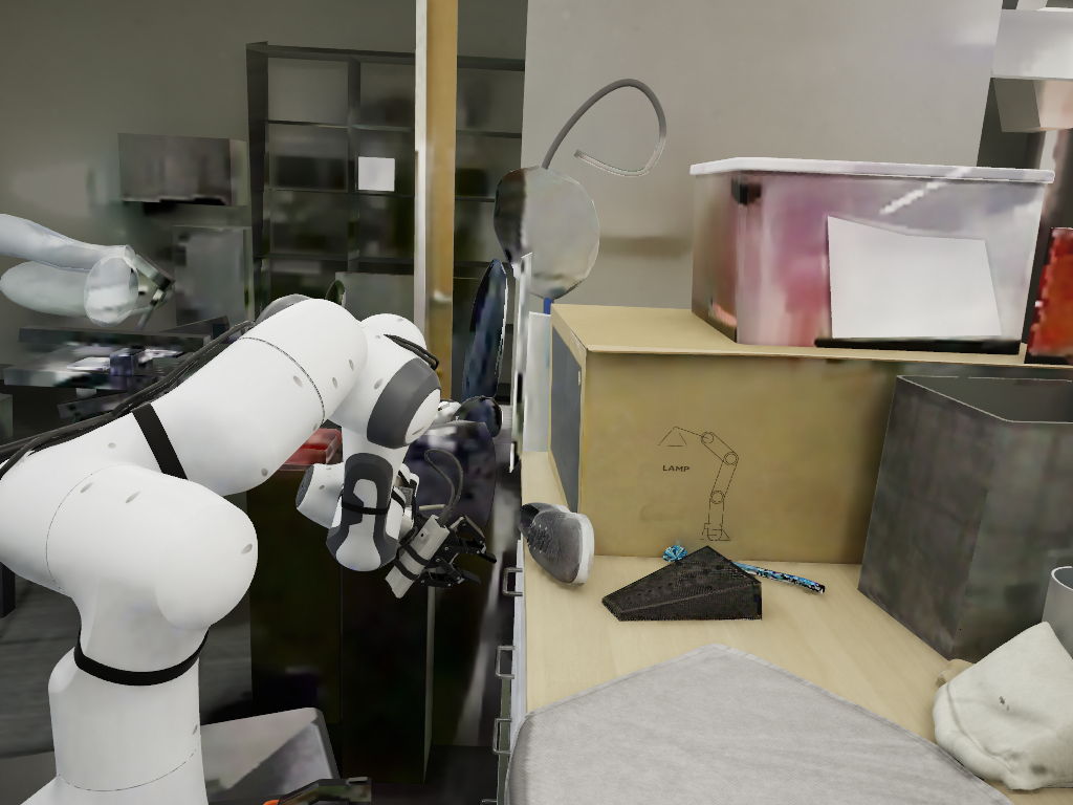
Input: What is the width of the clear plastic bin at 902,240 (feet)? Return JSON.
Output: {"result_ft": 0.9}
Input: Check the length of the clear plastic bin at 902,240. (in feet) Return JSON.
Output: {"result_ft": 1.8}
Input: Looking at this photo, what's the depth of the black wedge (feet)? Return JSON.
Output: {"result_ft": 3.9}
Input: I'm wondering how far the grey shoe at 555,530 is from the white crumpled cloth at 1023,705. (in feet) Return JSON.
Output: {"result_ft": 2.0}
